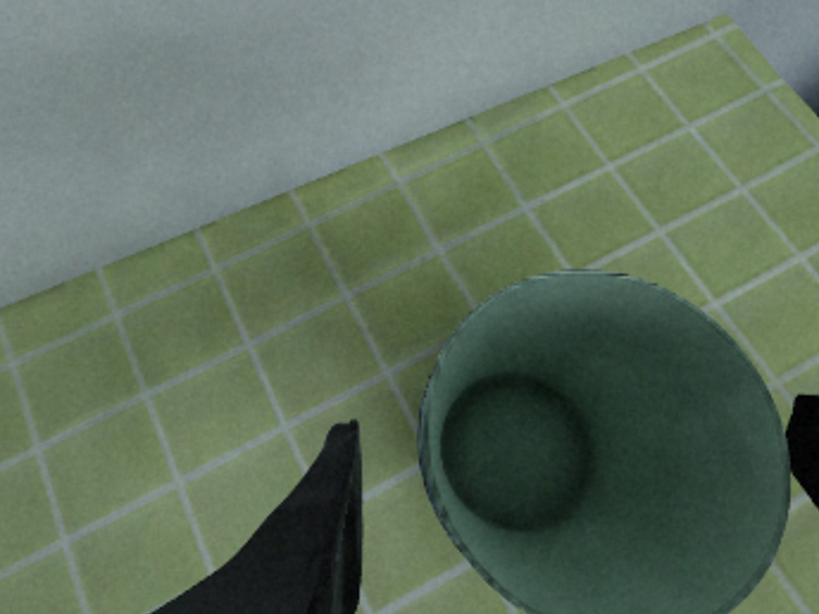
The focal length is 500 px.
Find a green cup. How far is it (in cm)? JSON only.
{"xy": [570, 477], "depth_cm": 17.7}
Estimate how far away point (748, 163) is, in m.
0.24
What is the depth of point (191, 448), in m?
0.20
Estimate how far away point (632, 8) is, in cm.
22.9
